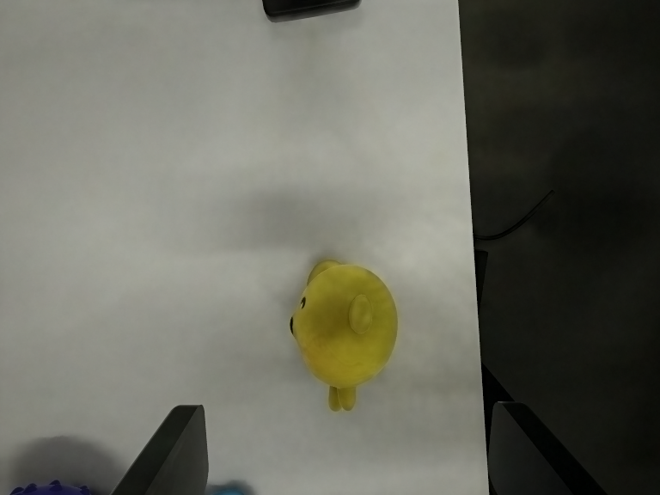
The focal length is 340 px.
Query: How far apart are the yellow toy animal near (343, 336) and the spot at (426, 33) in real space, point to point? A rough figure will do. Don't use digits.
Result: Six inches.
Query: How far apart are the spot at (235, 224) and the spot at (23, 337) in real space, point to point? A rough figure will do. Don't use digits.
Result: Six inches.
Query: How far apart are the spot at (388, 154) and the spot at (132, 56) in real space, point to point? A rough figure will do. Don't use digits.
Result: Five inches.
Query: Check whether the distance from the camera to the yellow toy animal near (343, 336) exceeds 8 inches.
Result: Nope.
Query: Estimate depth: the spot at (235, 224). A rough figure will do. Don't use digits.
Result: Seven inches.
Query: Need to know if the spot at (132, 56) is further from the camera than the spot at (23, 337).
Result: Nope.
